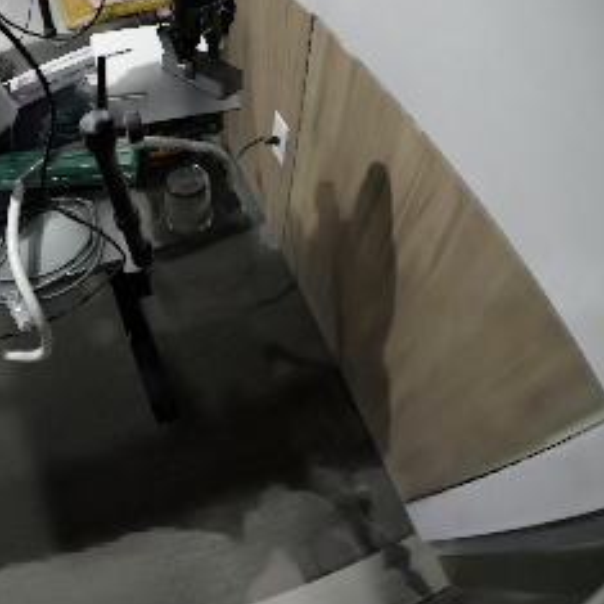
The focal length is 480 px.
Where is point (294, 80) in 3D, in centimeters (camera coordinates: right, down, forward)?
(-1.0, -54.9, 111.6)

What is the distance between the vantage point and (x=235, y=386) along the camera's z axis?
56.26 inches

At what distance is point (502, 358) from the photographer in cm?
74.1

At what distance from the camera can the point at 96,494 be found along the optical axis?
3.969 ft

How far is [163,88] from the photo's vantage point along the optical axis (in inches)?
25.94

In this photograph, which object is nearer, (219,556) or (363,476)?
(219,556)

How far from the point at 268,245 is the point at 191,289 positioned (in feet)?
1.045

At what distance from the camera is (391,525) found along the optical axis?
4.212 feet

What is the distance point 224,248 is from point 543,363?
4.009 feet

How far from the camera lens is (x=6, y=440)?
122.7 cm

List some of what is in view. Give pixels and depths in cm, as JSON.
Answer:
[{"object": "dark grey oblong block", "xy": [230, 78], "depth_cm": 61.6}, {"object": "dark grey cable coil", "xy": [24, 319], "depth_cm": 47.5}, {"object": "metal cup", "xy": [194, 191], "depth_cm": 54.9}]

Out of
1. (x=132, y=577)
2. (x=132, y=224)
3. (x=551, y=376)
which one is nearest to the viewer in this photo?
(x=132, y=224)

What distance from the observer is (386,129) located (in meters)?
0.834

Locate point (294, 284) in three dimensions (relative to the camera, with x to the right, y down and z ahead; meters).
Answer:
(-0.026, -0.061, 1.626)

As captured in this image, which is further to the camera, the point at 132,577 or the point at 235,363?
the point at 235,363

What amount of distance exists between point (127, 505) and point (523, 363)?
42.27 inches

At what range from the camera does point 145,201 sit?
2.024ft

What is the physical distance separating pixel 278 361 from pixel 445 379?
0.665 m
